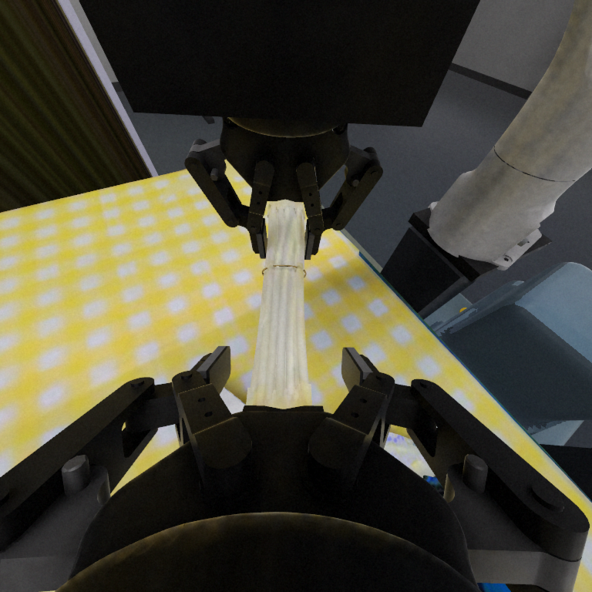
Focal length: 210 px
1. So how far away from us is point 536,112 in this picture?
25.1 centimeters
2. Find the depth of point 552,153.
25.3 centimeters
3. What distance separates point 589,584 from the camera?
20.1 centimeters
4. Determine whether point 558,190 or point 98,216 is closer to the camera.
point 558,190
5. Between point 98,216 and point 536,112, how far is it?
69.3 centimeters
